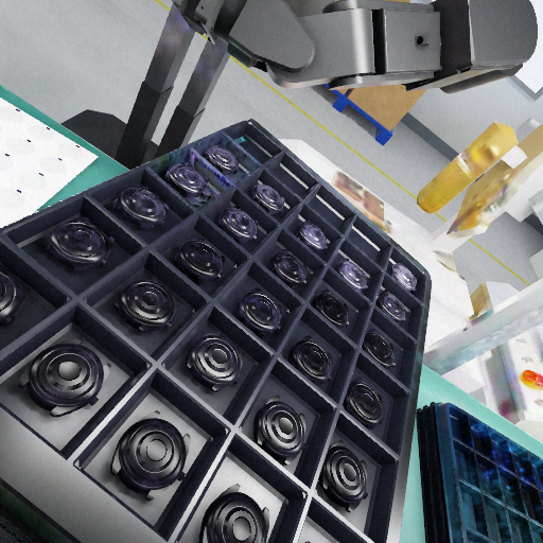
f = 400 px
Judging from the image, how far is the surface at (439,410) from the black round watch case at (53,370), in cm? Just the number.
58.2
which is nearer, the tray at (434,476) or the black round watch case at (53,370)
black round watch case
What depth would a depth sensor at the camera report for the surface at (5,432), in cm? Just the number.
18.7
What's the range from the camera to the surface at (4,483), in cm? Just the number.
17.6
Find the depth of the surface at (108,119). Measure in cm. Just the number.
136.3
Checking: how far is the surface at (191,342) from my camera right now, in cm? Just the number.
29.0
